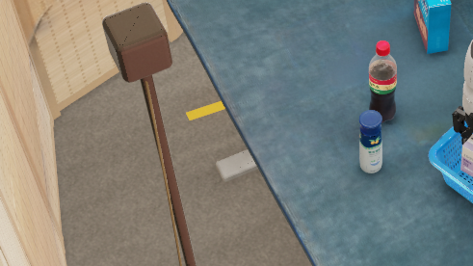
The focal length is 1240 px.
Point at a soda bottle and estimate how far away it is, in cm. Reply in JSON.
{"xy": [381, 88], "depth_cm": 276.0}
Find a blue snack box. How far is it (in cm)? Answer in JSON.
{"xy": [435, 34], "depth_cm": 293.4}
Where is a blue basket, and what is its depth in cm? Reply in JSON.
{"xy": [437, 152], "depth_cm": 269.0}
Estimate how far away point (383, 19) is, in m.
3.059
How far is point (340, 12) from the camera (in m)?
3.081
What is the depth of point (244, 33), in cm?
305.4
